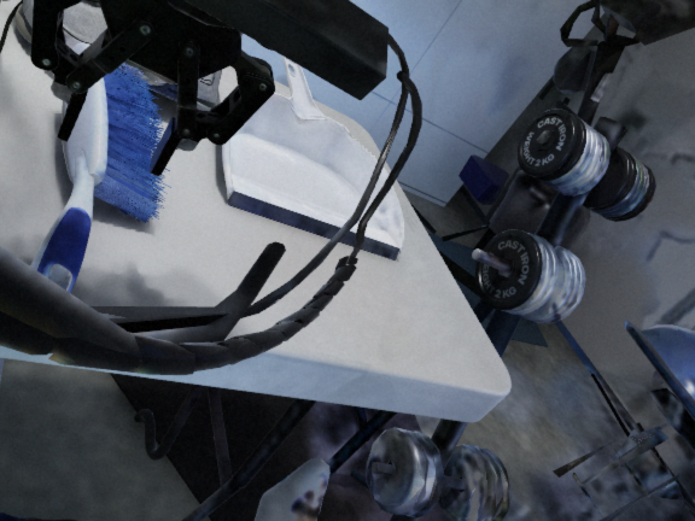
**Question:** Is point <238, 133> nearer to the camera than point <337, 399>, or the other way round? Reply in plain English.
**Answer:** I'd say point <337, 399>.

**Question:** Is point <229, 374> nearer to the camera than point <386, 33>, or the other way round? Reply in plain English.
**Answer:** I'd say point <386, 33>.

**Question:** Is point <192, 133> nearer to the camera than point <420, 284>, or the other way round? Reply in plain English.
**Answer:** I'd say point <192, 133>.

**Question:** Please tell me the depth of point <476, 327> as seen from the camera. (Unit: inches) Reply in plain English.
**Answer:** Depth: 27.5 in.

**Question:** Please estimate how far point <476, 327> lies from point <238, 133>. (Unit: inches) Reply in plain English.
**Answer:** Straight line: 14.7 in.

